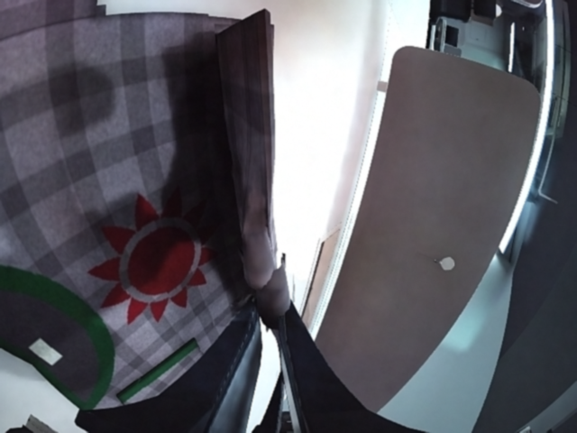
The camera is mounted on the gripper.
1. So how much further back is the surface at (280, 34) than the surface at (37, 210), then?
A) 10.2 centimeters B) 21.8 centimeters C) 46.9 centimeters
A
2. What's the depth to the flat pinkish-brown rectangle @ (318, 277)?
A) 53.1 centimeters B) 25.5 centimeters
A
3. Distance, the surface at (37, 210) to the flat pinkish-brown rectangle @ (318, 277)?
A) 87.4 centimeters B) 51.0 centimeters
B
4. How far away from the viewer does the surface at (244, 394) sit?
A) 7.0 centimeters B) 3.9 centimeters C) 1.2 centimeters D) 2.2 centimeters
A
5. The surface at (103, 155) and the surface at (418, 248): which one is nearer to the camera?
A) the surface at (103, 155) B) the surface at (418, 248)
A
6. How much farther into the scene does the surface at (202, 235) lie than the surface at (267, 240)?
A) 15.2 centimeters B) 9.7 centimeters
B
